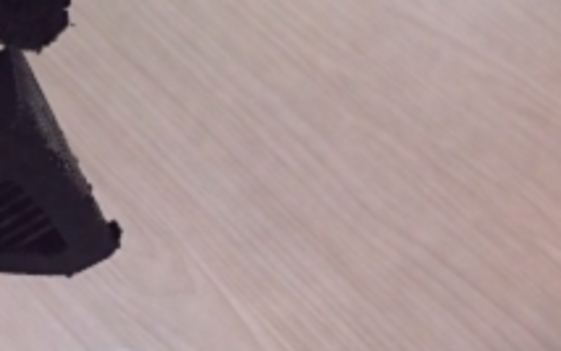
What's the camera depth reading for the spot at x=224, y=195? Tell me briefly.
It's roughly 62.7 cm from the lens.
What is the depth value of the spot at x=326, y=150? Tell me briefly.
65.5 cm from the camera.
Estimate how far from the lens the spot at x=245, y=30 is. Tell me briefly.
Depth: 70.9 cm.
